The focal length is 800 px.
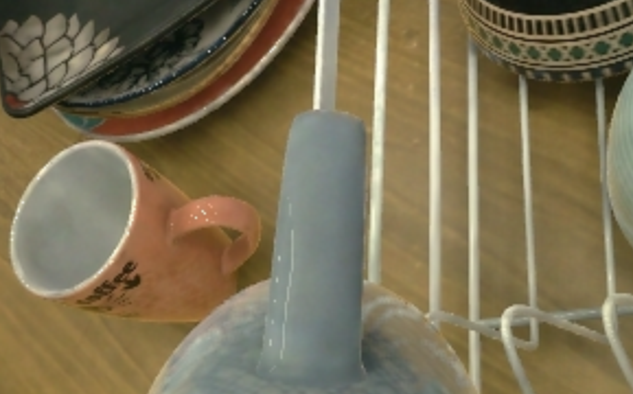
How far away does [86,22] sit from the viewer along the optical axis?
1.455 ft

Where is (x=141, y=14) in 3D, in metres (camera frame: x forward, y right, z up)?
(0.424, -0.090, 0.094)

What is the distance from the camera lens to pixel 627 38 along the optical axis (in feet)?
0.946

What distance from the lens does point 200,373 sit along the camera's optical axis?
0.110 m

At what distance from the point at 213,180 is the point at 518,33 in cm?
18.3

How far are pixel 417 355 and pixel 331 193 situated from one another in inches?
1.10

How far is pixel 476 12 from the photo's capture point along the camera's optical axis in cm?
31.6

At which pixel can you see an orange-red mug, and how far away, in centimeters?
(136, 265), 31.8 centimeters

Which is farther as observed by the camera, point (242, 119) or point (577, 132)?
point (242, 119)

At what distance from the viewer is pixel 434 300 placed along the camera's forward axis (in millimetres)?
271

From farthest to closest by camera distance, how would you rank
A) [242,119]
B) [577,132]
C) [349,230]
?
[242,119], [577,132], [349,230]

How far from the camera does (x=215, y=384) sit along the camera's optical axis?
0.339 feet

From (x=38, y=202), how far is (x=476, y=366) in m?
0.200

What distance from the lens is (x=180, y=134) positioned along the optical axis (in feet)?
1.469

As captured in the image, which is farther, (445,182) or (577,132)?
(445,182)

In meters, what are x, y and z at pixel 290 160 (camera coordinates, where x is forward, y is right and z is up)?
(0.126, -0.004, 0.006)

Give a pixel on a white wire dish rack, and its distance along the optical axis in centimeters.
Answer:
(434, 314), 23.7 centimeters

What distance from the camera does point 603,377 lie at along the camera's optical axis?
288 mm

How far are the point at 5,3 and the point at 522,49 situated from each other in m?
0.300
